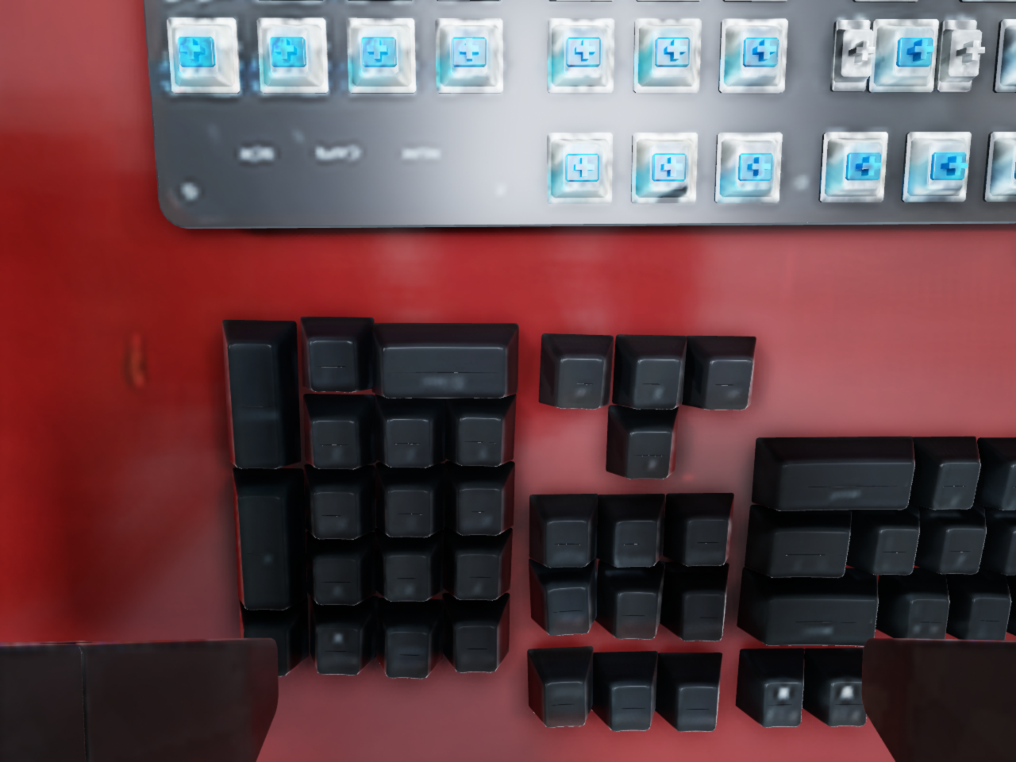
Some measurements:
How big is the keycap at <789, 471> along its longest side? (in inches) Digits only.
1.6

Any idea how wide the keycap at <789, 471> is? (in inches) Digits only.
0.8

